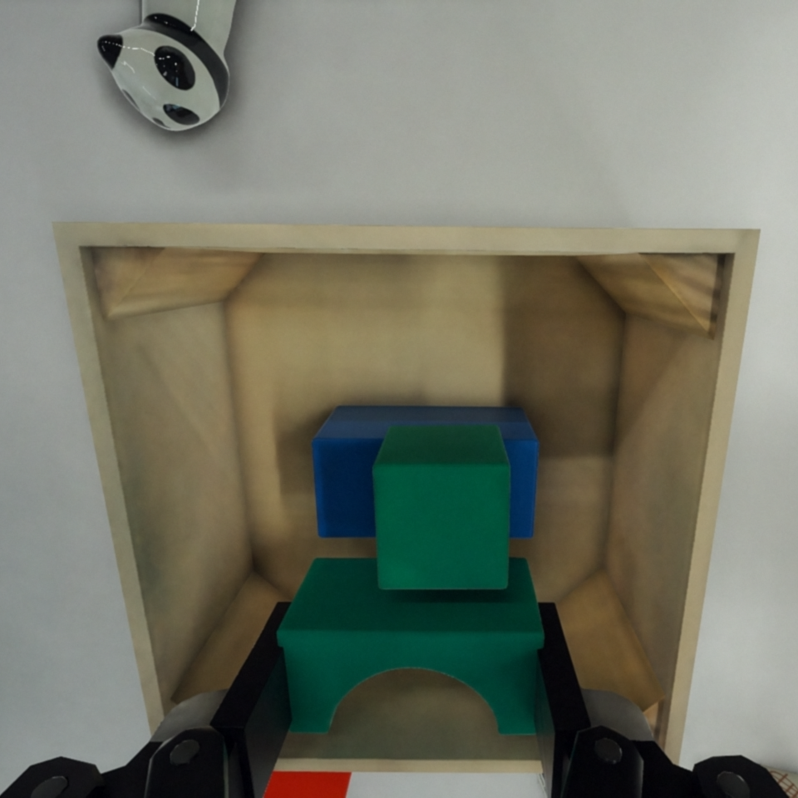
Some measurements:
Query: For my lab report, what is the width of the green block located at column 422, row 478?
Result: 2.8 cm.
Query: the depth at the panda figurine located at column 169, row 36?
Result: 12.3 cm.
